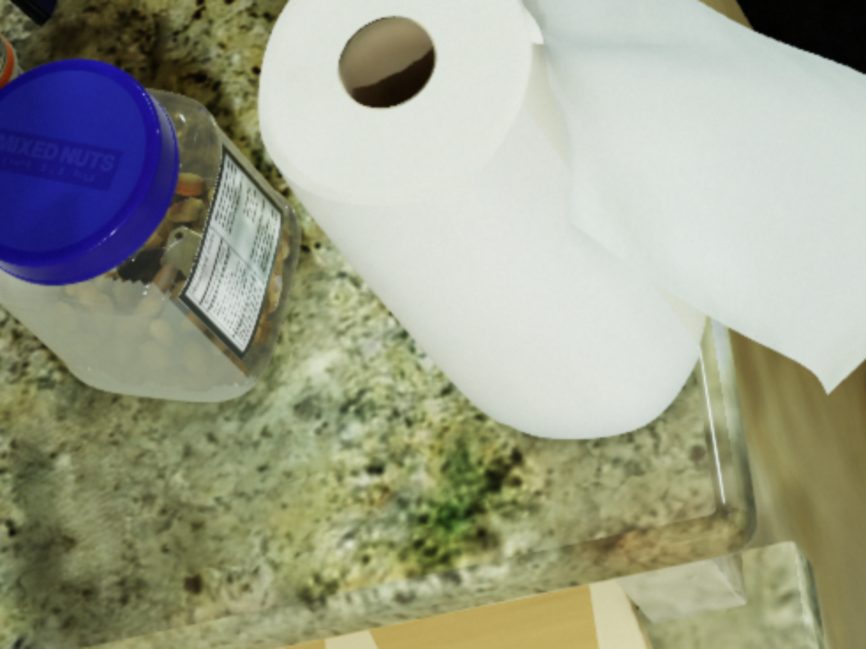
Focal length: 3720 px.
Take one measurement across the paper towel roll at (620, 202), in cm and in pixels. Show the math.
True span ~ 22.7 cm
Edge pixels: (517, 429), (710, 8)
Span in the image = sqrt((710 - 517)**2 + (429 - 8)**2) = 463 px
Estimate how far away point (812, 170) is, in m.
1.771
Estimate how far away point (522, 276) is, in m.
1.678
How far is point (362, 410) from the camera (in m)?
1.891
